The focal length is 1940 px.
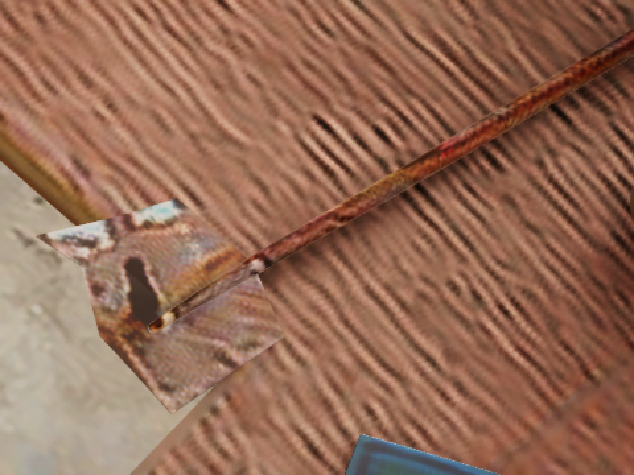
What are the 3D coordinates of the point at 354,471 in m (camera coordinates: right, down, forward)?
(0.007, 0.041, 0.336)

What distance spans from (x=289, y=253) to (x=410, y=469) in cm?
4.4

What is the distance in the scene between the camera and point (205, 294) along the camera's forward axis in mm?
342

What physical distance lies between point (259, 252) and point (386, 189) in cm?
2.7

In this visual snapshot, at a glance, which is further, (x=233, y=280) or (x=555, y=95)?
(x=555, y=95)

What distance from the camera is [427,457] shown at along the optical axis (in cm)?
33.9

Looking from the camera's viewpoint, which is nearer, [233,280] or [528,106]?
[233,280]

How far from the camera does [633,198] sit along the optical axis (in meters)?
0.359

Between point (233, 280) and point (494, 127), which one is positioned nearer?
point (233, 280)

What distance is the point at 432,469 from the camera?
339 mm

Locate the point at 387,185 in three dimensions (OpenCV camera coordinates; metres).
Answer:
(0.013, -0.010, 0.357)

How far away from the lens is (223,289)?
34.3 centimetres

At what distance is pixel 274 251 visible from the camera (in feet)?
1.139

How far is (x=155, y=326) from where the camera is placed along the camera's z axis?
0.338m

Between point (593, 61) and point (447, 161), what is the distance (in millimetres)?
38

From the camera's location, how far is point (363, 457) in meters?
0.337

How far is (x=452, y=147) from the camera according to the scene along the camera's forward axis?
36.2 cm

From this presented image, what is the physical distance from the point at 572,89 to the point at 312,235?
0.062 metres

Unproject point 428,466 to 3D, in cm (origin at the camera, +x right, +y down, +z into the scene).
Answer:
(2.0, 4.0, 33.9)
